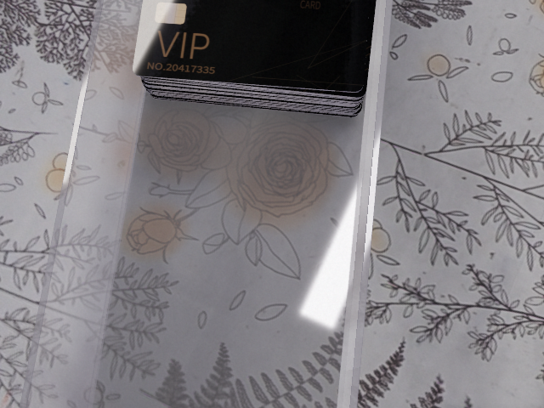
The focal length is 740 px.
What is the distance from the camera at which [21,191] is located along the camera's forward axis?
0.977 ft

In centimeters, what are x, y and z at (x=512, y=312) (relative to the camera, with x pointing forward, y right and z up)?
(27.7, 9.0, -4.1)

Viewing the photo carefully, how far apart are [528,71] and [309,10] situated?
0.09 meters

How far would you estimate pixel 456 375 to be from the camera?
27.3 cm

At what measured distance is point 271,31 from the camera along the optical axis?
0.28m

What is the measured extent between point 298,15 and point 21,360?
16.7cm

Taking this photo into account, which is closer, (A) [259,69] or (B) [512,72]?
(A) [259,69]

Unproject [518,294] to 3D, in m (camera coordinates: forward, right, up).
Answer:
(0.279, 0.093, -0.034)

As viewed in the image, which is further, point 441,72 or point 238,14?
point 441,72

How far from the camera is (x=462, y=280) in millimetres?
281

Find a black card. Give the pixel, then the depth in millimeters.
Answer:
(371, 22), 276 millimeters

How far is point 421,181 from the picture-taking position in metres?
0.29

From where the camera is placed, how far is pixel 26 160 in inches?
11.84

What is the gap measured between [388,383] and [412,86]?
4.66 inches

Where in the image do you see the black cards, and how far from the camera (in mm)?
(223, 104), 298 mm

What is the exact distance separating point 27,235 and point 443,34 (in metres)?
0.19

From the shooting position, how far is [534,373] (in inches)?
10.69

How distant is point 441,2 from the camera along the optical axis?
12.16 inches

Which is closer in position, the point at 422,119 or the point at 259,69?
the point at 259,69
